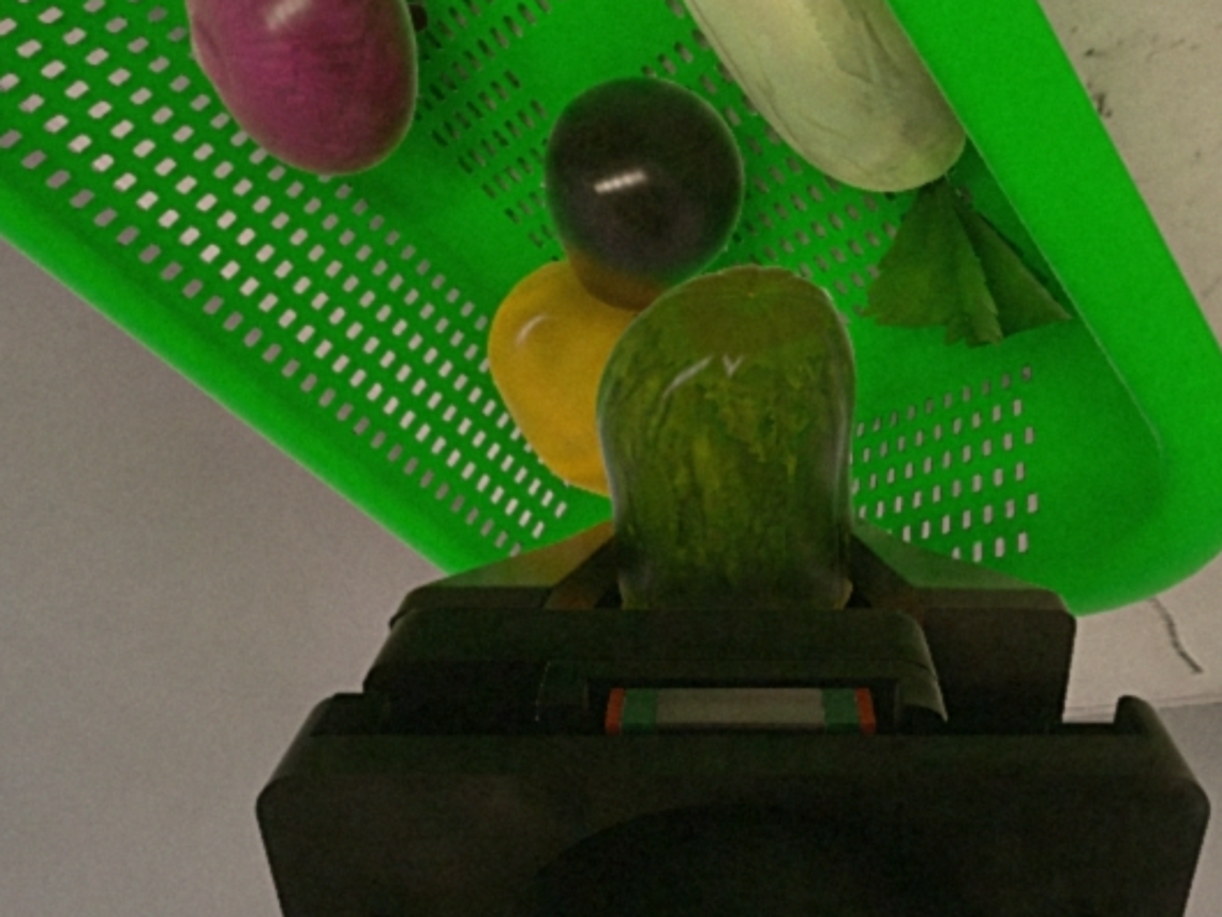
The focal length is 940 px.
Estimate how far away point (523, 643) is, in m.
0.115
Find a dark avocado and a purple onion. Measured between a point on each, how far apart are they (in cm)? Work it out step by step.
Dark avocado: at (643, 160), depth ≈ 24.4 cm
Purple onion: at (343, 49), depth ≈ 23.6 cm
Difference in the image plane ≈ 7.9 cm
Depth difference = 24.4 − 23.6 = 0.8 cm
Straight-line distance = √(difference in the image plane² + depth difference²) = √(7.9² + 0.8²) = 7.9 cm
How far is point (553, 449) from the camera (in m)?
0.320
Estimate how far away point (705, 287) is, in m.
0.150
